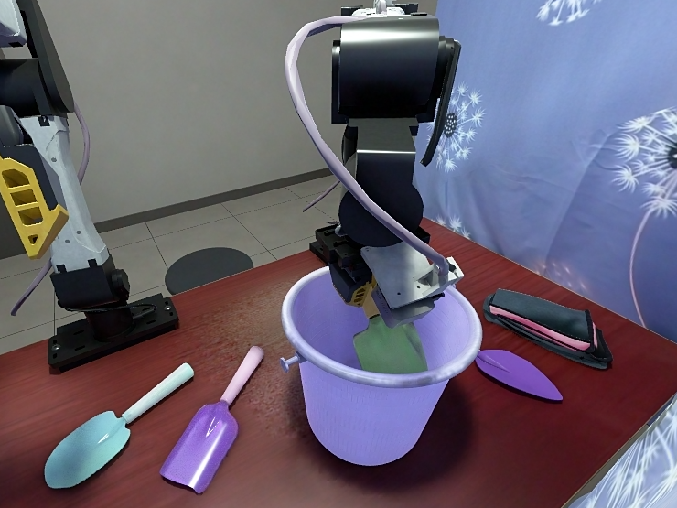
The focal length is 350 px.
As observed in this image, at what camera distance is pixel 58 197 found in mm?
207

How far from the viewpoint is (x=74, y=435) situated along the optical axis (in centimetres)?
40.5

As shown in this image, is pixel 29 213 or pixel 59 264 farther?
pixel 59 264

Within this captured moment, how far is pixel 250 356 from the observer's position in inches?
20.26

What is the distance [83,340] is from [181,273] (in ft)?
2.289

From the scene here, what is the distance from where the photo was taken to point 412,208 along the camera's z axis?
241mm

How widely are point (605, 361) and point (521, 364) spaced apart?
11.6cm

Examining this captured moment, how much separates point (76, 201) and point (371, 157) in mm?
418

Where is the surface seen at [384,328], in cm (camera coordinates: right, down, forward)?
(5.1, 8.6, 41.0)

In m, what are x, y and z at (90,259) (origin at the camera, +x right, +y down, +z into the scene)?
(-0.343, 0.007, 0.441)

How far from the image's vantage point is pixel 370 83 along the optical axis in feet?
0.858

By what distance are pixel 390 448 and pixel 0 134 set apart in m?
0.437

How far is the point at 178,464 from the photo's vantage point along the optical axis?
1.268 ft

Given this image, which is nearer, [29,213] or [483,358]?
[29,213]

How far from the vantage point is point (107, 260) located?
1.561ft

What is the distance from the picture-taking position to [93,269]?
1.454ft

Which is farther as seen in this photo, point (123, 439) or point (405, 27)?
point (123, 439)
